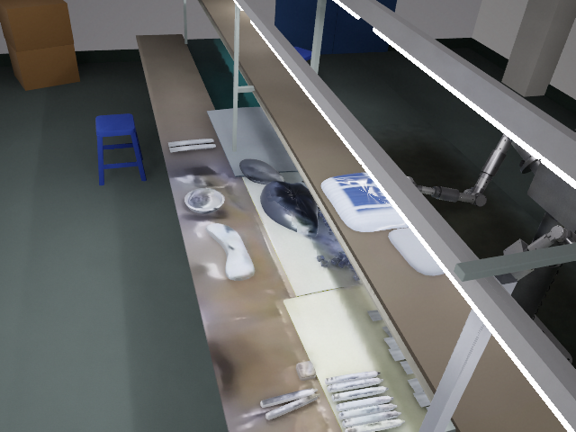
- Which is the more faraway one, the cream board at 298,247 or the thin whitish-grey rod at 305,401?
- The cream board
- Which is the more faraway one, the round tub at 203,200 or the spot at 555,286?
- The spot at 555,286
- Which is the more faraway one, the spot at 101,288 or the spot at 535,287?
- The spot at 101,288
